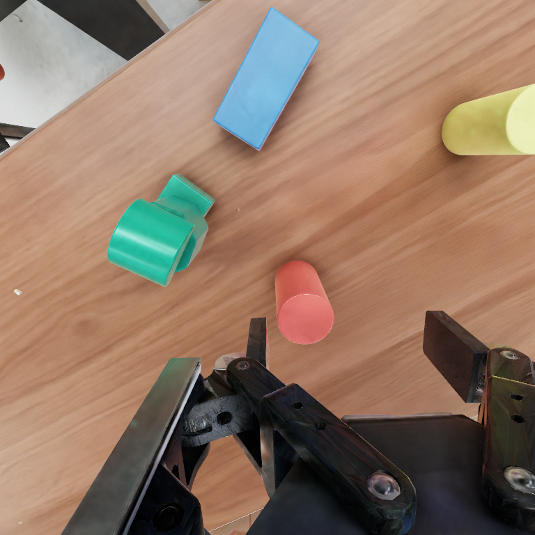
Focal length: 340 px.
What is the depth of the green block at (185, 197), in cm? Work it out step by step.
Physical size ≈ 2.9 cm
Endpoints: (166, 185), (207, 211)
Size in pixels = sqrt((207 - 166)^2 + (211 - 185)^2) = 49 px
Distance = focal length * physical size / size in pixels = 340 * 2.9 / 49 = 20.1 cm
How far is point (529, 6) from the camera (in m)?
0.187
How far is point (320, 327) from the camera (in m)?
0.178
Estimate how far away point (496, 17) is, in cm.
18.8
